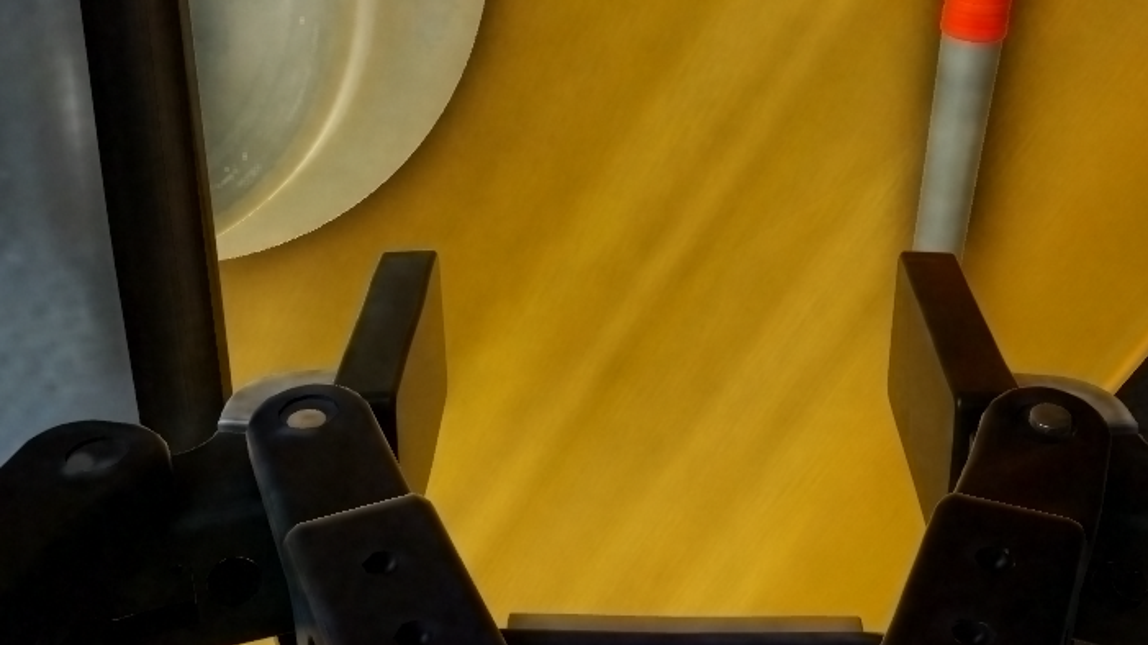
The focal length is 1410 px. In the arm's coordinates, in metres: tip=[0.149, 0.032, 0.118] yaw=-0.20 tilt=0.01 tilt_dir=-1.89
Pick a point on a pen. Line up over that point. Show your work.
Pen: pixel (975, 77)
Where the gripper would land: (653, 61)
Error right in the picture ~ 0.060 m
Error up in the picture ~ 0.002 m
Picture right, in the arm's axes = (cos(yaw), sin(yaw)) = (cos(-0.20), sin(-0.20)) = (0.980, -0.199)
Picture up, in the arm's axes = (-sin(yaw), cos(yaw)) = (0.199, 0.980)
Move = error right * picture right + error up * picture up = 0.060 * (0.980, -0.199) + 0.002 * (0.199, 0.980) = (0.059, -0.010) m
Target = tip + move = (0.149, 0.032) + (0.059, -0.010) = (0.208, 0.022) m
Length of the move = sqrt(0.059**2 + (-0.010)**2) = 0.060 m
Already lined up (within 0.02 m)? 0.060 >= 0.02, so no
